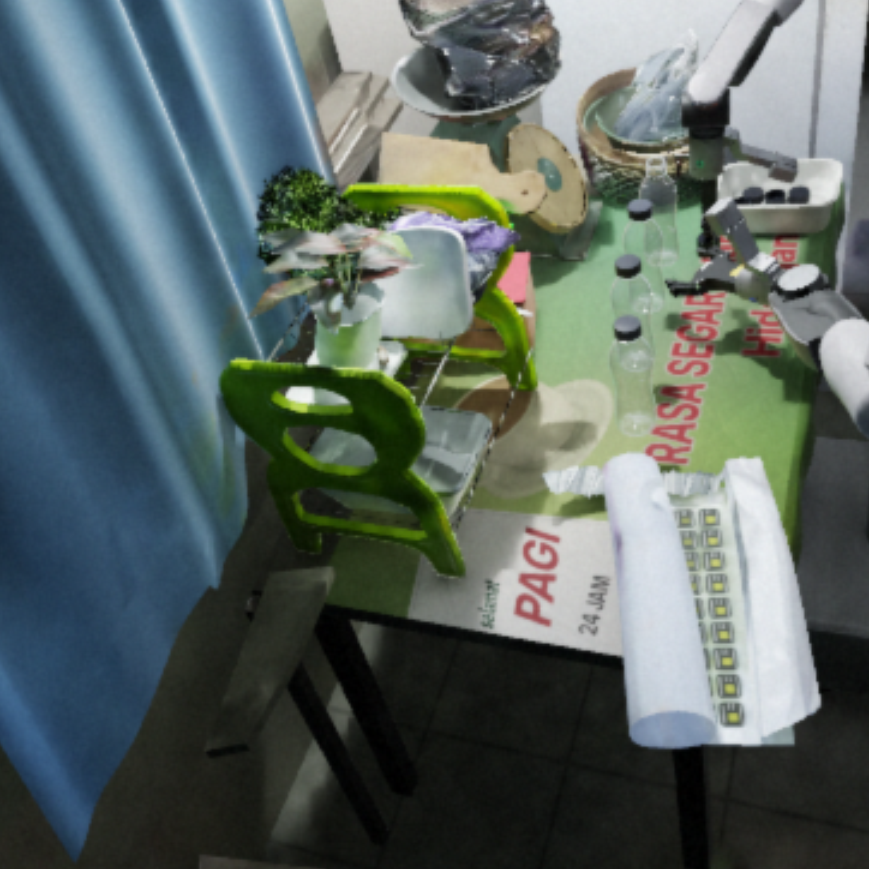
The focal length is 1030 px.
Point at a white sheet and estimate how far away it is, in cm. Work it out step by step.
Position in the image: (706, 550)
Edge pixels: (647, 456), (743, 743)
Apparent size = √((743 - 647)² + (743 - 456)²) = 303 px
Real size ≈ 40.6 cm
Distance = focal length × real size / apparent size = 1030 × 40.6 / 303 = 138.0 cm
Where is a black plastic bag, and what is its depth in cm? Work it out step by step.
Position in the image: (476, 8)
Edge pixels: (431, 47), (547, 5)
Apparent size = √((547 - 431)² + (47 - 5)²) = 123 px
Real size ≈ 21.7 cm
Distance = focal length × real size / apparent size = 1030 × 21.7 / 123 = 181.7 cm
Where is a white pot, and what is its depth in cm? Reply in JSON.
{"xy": [358, 313], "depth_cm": 135.5}
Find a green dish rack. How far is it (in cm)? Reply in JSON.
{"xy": [243, 392], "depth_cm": 137.4}
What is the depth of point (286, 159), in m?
1.591
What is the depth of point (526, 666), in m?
2.207
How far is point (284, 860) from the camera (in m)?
2.022
